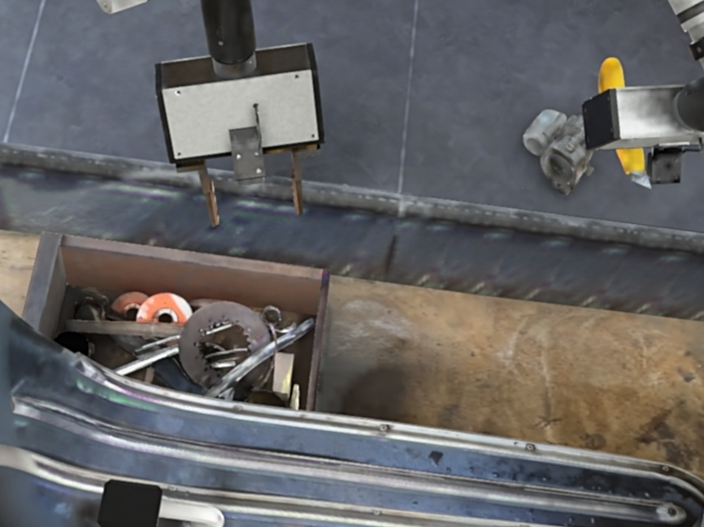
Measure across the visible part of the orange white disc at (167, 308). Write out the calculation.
Real span ≈ 5.4 cm
Opposite edges: (140, 306), (191, 310)
Apparent span = √((191 − 140)² + (310 − 306)²) = 51 px
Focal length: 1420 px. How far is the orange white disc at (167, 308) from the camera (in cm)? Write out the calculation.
Distance = focal length × real span ÷ apparent span = 1420 × 5.4 ÷ 51 = 150.4 cm
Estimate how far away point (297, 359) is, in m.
1.503
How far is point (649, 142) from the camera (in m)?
1.236
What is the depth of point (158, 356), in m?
1.484
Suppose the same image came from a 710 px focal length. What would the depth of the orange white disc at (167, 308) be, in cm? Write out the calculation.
Distance = focal length × real span ÷ apparent span = 710 × 5.4 ÷ 51 = 75.2 cm
